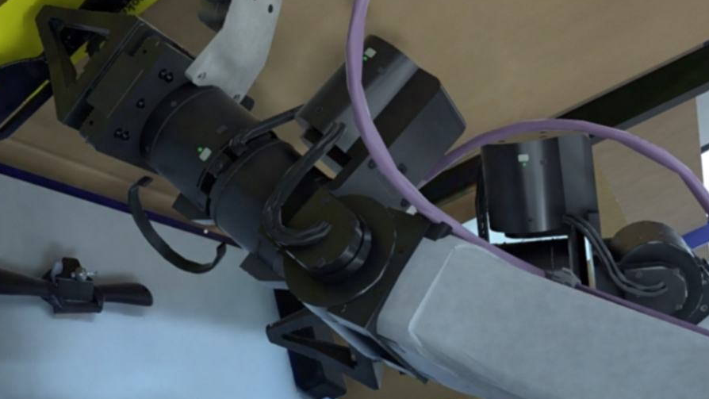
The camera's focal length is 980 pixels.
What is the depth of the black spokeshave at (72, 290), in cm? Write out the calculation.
Real size ≈ 4.5 cm
Opposite edges: (72, 257), (72, 318)
Size in the image = 318 − 257 = 61 px
Distance from the camera = focal length × real size / size in the image = 980 × 4.5 / 61 = 72.3 cm
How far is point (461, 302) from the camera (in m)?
0.406
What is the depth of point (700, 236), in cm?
217.6
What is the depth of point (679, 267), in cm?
60.7
